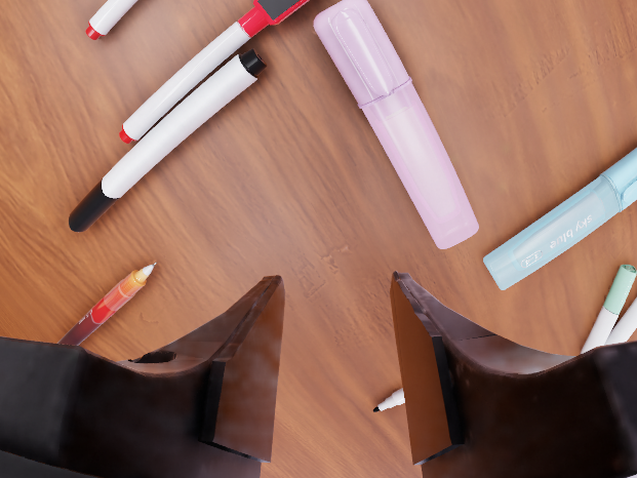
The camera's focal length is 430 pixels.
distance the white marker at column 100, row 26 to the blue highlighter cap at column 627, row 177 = 0.25m
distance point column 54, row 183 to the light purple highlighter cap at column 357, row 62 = 0.16m
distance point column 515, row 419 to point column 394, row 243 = 0.16m
